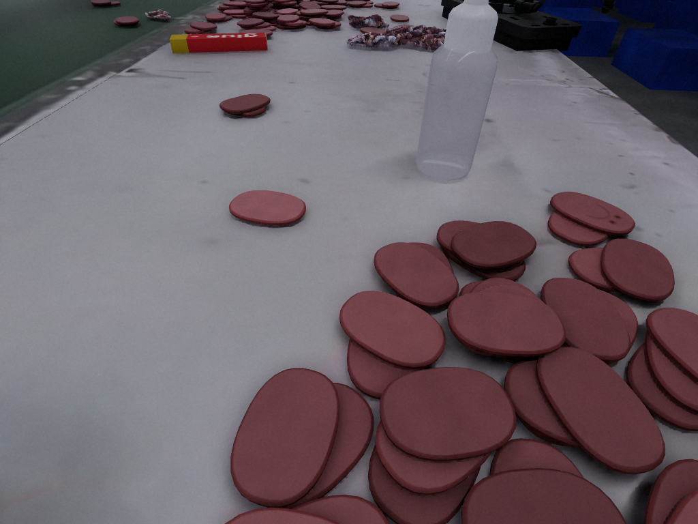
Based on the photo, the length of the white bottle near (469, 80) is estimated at 58 millimetres.
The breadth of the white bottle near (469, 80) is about 29 millimetres.
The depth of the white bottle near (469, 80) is 165 millimetres.
